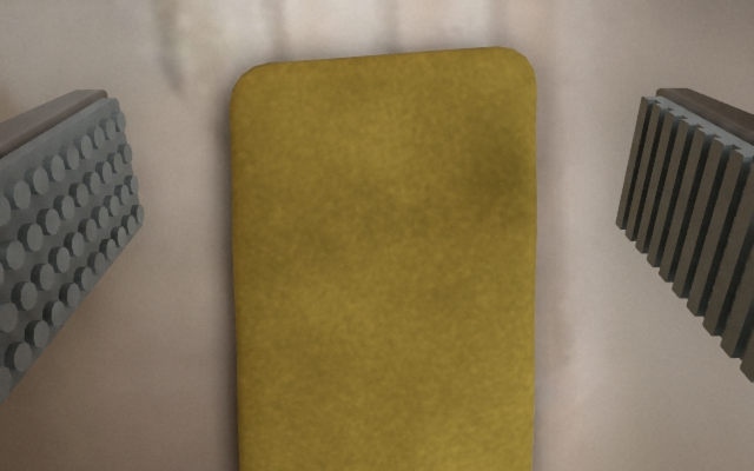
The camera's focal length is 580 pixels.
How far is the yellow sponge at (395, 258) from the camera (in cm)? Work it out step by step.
Real size ≈ 6.8 cm
Opposite edges: (233, 258), (536, 258)
Size in the image = 536 - 233 = 303 px
Distance from the camera = focal length * real size / size in the image = 580 * 6.8 / 303 = 13.0 cm
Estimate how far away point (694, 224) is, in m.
0.074
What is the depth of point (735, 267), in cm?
6.6
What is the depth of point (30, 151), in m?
0.066
